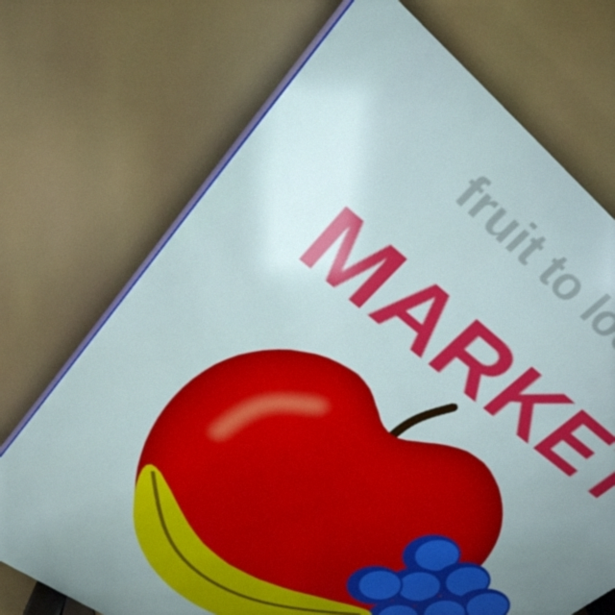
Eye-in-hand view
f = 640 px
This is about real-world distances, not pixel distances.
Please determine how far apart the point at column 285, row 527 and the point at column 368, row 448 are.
Approx. 0.8 inches.
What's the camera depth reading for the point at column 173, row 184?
Approx. 3.5 inches.
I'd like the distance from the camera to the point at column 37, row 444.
Approx. 3.6 inches.
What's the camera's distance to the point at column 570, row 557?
Approx. 3.9 inches.
